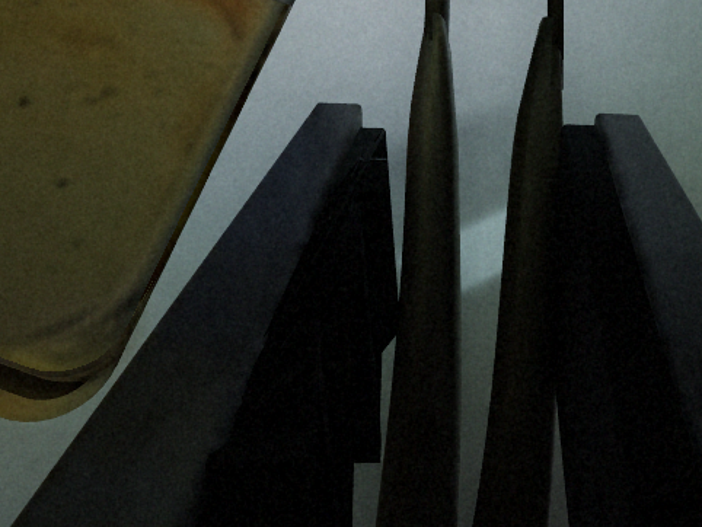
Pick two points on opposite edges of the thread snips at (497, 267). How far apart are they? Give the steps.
Real span ≈ 1.3 cm
Edge pixels: (401, 259), (554, 272)
Span in pixels = √((554 − 401)² + (272 − 259)²) = 154 px
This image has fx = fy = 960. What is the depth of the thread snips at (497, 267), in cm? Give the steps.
Distance from the camera = focal length × real span ÷ span in pixels = 960 × 1.3 ÷ 154 = 8.1 cm
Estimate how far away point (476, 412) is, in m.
0.115
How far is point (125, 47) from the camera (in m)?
0.130
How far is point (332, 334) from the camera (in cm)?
5.4
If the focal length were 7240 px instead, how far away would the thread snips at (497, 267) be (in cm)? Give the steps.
Distance from the camera = focal length × real span ÷ span in pixels = 7240 × 1.3 ÷ 154 = 61.1 cm
